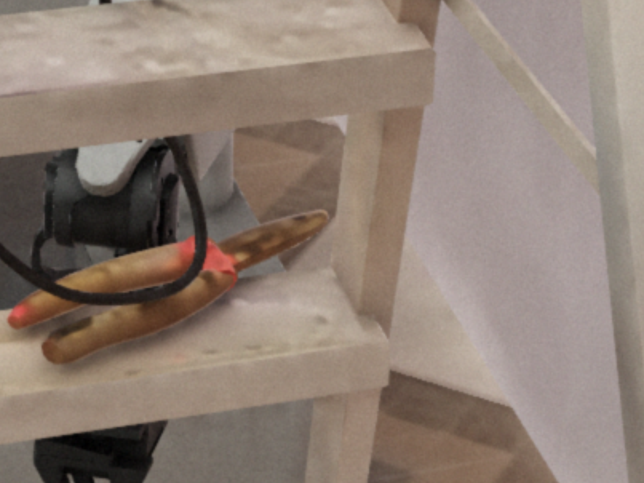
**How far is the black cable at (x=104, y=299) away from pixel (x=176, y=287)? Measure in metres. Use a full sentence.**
distance from the black cable at (x=104, y=299) to pixel (x=176, y=287) is roughly 0.04 metres

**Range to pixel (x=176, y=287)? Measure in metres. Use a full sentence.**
Along the camera's viewing axis, pixel (x=176, y=287) is 1.33 metres out.

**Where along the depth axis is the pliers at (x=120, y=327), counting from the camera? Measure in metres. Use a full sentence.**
The camera sees the pliers at (x=120, y=327) at a depth of 1.37 metres.

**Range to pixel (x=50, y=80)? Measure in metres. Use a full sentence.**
The image puts pixel (x=50, y=80) at a depth of 1.17 metres.

